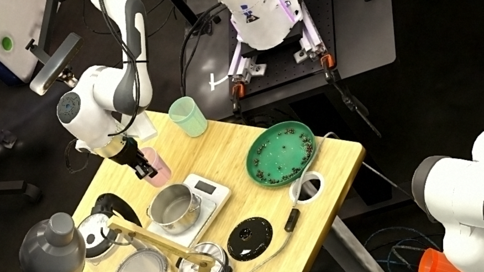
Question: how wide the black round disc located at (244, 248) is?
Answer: Around 0.12m across.

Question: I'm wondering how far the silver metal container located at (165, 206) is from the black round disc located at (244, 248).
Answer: Close to 0.27m.

